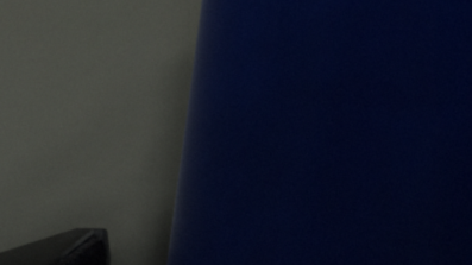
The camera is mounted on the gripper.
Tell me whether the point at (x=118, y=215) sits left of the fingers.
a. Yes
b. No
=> a
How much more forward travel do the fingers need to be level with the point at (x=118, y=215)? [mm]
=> 19 mm.
